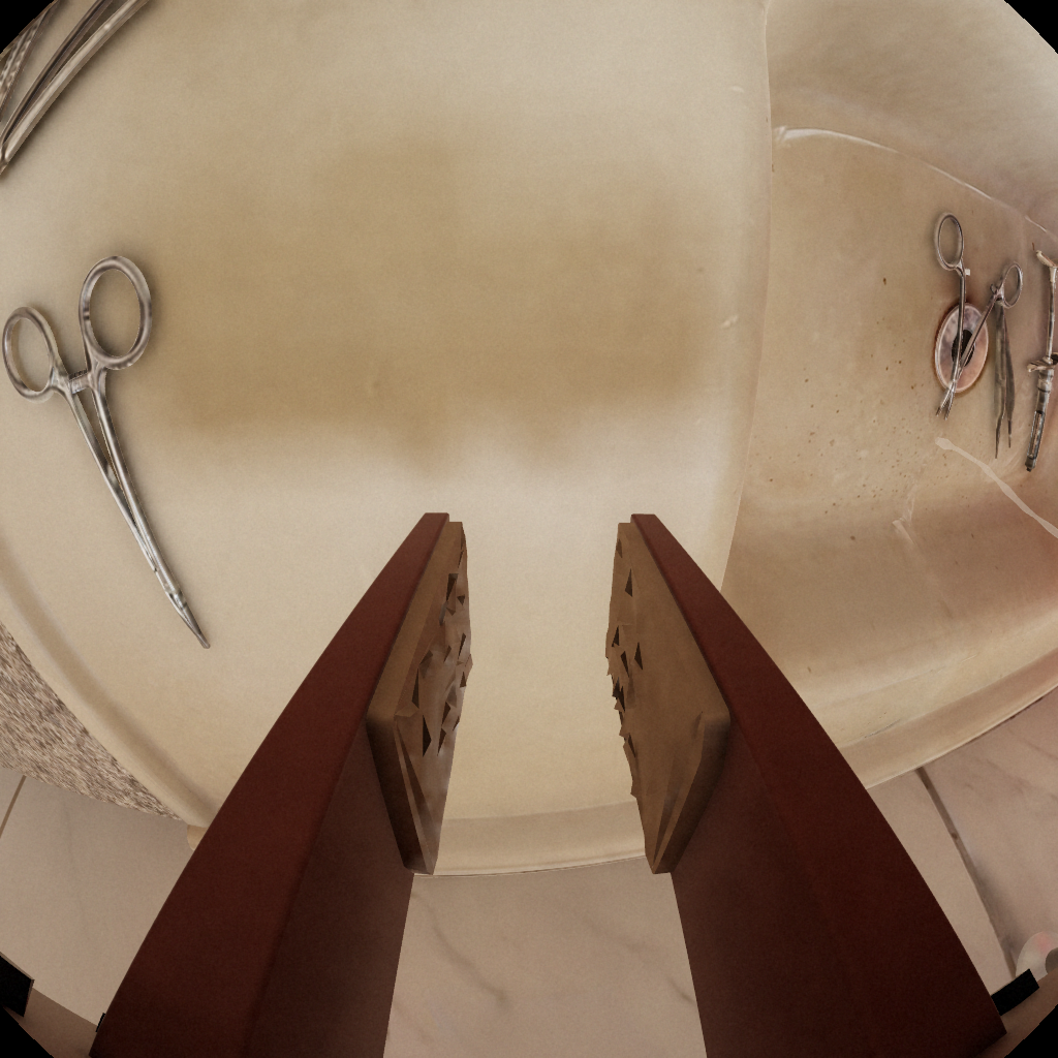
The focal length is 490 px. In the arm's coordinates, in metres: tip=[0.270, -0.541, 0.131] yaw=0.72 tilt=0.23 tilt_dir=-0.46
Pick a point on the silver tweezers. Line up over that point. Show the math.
Silver tweezers: at (1004, 359)
Spot straight below the gripper: (516, 441)
Gap right in the image ≈ 0.315 m
Gap up in the image ≈ 0.032 m
Image right, in the arm's axes = (cos(yaw), sin(yaw)) = (cos(0.72), sin(0.72)) = (0.752, 0.659)
Image up, in the arm's axes = (-sin(yaw), cos(yaw)) = (-0.659, 0.752)
Move = gap right × image right + gap up × image up = 0.315 × (0.752, 0.659) + 0.032 × (-0.659, 0.752) = (0.216, 0.232) m
Target = tip + move = (0.270, -0.541) + (0.216, 0.232) = (0.486, -0.309) m
Distance to move = √(0.216² + 0.232²) = 0.317 m
Lined up before the move (within 0.02 m)? 0.317 ≥ 0.02, so no
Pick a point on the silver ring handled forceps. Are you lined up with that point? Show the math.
Silver ring handled forceps: at (98, 367)
Spot straight below the gripper: (516, 441)
Gap right in the image ≈ -0.107 m
Gap up in the image ≈ 0.033 m
Image right, in the arm's axes = (cos(yaw), sin(yaw)) = (cos(0.72), sin(0.72)) = (0.752, 0.659)
Image up, in the arm's axes = (-sin(yaw), cos(yaw)) = (-0.659, 0.752)
Move = gap right × image right + gap up × image up = -0.107 × (0.752, 0.659) + 0.033 × (-0.659, 0.752) = (-0.102, -0.046) m
Target = tip + move = (0.270, -0.541) + (-0.102, -0.046) = (0.168, -0.587) m
Distance to move = √((-0.102)² + (-0.046)²) = 0.112 m
Lined up (within 0.02 m)? 0.112 ≥ 0.02, so no
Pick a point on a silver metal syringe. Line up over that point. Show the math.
Silver metal syringe: at (1048, 368)
Spot straight below the gripper: (516, 441)
Gap right in the image ≈ 0.380 m
Gap up in the image ≈ 0.038 m
Image right, in the arm's axes = (cos(yaw), sin(yaw)) = (cos(0.72), sin(0.72)) = (0.752, 0.659)
Image up, in the arm's axes = (-sin(yaw), cos(yaw)) = (-0.659, 0.752)
Move = gap right × image right + gap up × image up = 0.380 × (0.752, 0.659) + 0.038 × (-0.659, 0.752) = (0.261, 0.279) m
Target = tip + move = (0.270, -0.541) + (0.261, 0.279) = (0.531, -0.262) m
Distance to move = √(0.261² + 0.279²) = 0.382 m
Lined up before the move (within 0.02 m)? 0.382 ≥ 0.02, so no
